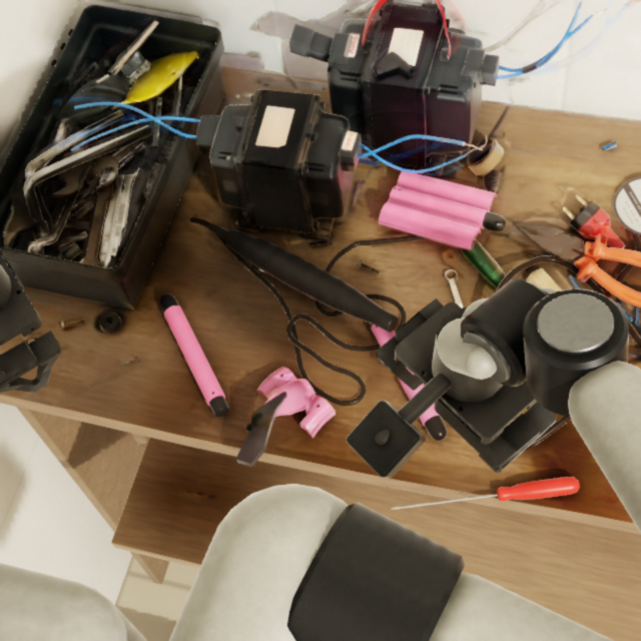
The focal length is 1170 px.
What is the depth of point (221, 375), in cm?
117.6
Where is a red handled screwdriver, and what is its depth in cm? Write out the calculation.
Position in the image: (523, 490)
Opposite edges: (390, 508), (578, 484)
Apparent size = sqrt((578 - 390)^2 + (508 - 484)^2) = 190 px
Actual size ≈ 17.4 cm
Depth = focal length * actual size / apparent size = 1170 * 17.4 / 190 = 107.1 cm
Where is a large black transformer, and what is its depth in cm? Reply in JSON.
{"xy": [453, 73], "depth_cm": 117.1}
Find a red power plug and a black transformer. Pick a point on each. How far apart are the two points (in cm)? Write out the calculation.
Red power plug: at (593, 212), depth ≈ 119.6 cm
Black transformer: at (259, 140), depth ≈ 116.2 cm
Difference in the image plane ≈ 34.8 cm
Depth difference = 119.6 - 116.2 = 3.4 cm
Distance = sqrt(difference in the image plane^2 + depth difference^2) = sqrt(34.8^2 + 3.4^2) = 35.0 cm
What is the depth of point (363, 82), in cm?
116.6
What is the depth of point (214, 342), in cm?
119.5
